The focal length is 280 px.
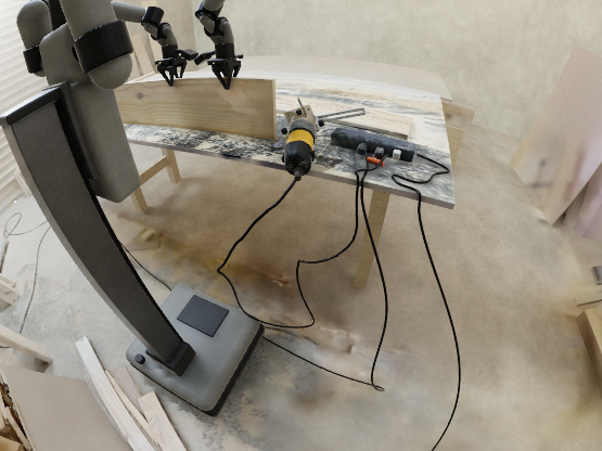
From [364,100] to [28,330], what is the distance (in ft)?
7.729

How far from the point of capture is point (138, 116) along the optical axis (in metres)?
0.969

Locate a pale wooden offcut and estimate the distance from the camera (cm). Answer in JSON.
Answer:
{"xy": [168, 435], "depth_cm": 85.6}

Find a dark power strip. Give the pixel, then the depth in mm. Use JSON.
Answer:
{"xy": [381, 142], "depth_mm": 733}

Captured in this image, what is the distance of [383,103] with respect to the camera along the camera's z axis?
1125 mm

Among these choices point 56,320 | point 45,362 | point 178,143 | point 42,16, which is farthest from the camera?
point 56,320

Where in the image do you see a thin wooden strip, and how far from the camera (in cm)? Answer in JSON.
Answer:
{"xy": [138, 413], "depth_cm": 91.6}

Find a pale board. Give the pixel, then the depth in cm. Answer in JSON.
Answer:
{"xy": [197, 99], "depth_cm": 82.3}

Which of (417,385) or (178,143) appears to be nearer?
(178,143)

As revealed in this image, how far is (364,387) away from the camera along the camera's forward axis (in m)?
1.093

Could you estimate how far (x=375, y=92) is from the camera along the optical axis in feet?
4.121

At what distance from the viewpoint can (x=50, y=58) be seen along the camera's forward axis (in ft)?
1.092

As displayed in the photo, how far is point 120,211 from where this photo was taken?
78.25 inches

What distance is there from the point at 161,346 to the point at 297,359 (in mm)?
626

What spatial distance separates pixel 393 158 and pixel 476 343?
113.5 centimetres

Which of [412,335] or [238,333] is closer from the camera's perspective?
[238,333]

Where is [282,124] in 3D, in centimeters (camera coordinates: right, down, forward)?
(-6.2, -34.5, 92.2)

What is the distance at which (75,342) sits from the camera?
1.142 metres

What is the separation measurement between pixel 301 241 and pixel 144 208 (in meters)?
1.252

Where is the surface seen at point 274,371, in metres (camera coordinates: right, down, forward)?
(-0.113, 0.656, 1.158)

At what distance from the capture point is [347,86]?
1.330 meters
